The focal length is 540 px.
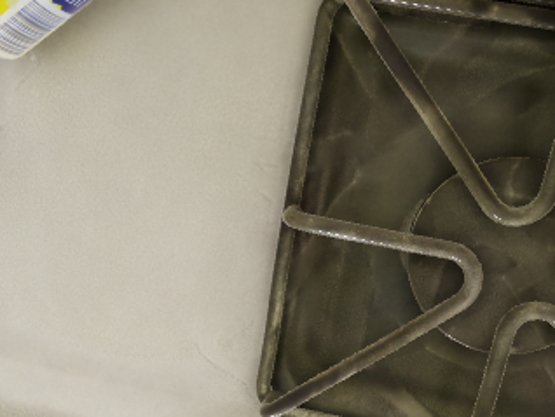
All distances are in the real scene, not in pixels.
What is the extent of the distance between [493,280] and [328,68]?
0.421 ft

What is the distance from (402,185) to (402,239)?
56mm

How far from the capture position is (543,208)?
0.220 meters

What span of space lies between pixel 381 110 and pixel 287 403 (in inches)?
6.02

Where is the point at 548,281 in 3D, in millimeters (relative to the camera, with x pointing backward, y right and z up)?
(-244, 128, -35)

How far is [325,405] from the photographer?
0.282 metres

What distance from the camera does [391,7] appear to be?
10.35 inches

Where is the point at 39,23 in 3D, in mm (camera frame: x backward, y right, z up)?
(-255, -103, 79)

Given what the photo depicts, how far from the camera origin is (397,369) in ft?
0.935

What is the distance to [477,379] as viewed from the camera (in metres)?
0.277

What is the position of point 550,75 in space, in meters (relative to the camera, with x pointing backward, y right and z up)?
(-0.260, 0.131, 0.062)

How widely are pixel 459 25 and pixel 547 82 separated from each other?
0.168 feet

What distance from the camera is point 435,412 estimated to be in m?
0.276

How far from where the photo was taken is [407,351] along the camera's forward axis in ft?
0.929

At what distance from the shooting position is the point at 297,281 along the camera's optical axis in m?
0.280

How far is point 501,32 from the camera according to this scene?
25.5 cm
